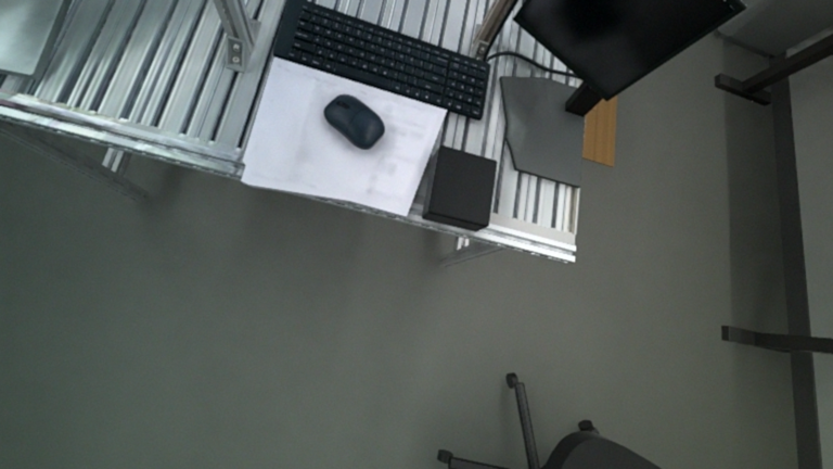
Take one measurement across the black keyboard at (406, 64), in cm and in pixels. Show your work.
Actual span ≈ 37.3 cm
Edges: (281, 25), (486, 90)
Span in pixels = √((486 - 281)² + (90 - 25)²) = 215 px
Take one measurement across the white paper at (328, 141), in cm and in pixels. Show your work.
Actual span ≈ 27.8 cm
Edges: (255, 119), (423, 171)
Span in pixels = √((423 - 255)² + (171 - 119)²) = 176 px
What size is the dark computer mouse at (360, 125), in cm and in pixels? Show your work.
Actual span ≈ 10.0 cm
Edges: (332, 100), (378, 141)
Span in pixels = √((378 - 332)² + (141 - 100)²) = 62 px
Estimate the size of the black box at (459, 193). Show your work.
Actual span ≈ 12.6 cm
Edges: (454, 226), (467, 152)
Span in pixels = √((467 - 454)² + (226 - 152)²) = 75 px
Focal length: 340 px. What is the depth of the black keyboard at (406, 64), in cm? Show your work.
Distance from the camera = focal length · actual span / span in pixels = 340 · 37.3 / 215 = 59.0 cm
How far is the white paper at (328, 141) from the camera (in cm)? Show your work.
Distance from the camera = focal length · actual span / span in pixels = 340 · 27.8 / 176 = 53.7 cm
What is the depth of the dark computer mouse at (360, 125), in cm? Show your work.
Distance from the camera = focal length · actual span / span in pixels = 340 · 10.0 / 62 = 54.8 cm
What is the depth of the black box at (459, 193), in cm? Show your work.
Distance from the camera = focal length · actual span / span in pixels = 340 · 12.6 / 75 = 57.1 cm
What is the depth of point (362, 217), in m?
1.32
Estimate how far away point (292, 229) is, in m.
1.25
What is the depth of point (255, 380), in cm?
113.4
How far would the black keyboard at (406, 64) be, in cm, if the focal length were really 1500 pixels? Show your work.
Distance from the camera = focal length · actual span / span in pixels = 1500 · 37.3 / 215 = 260.2 cm
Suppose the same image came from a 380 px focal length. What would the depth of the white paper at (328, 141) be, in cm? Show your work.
Distance from the camera = focal length · actual span / span in pixels = 380 · 27.8 / 176 = 60.0 cm
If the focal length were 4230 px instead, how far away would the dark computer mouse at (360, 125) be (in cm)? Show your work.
Distance from the camera = focal length · actual span / span in pixels = 4230 · 10.0 / 62 = 682.3 cm
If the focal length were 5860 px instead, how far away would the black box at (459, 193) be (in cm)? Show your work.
Distance from the camera = focal length · actual span / span in pixels = 5860 · 12.6 / 75 = 984.5 cm
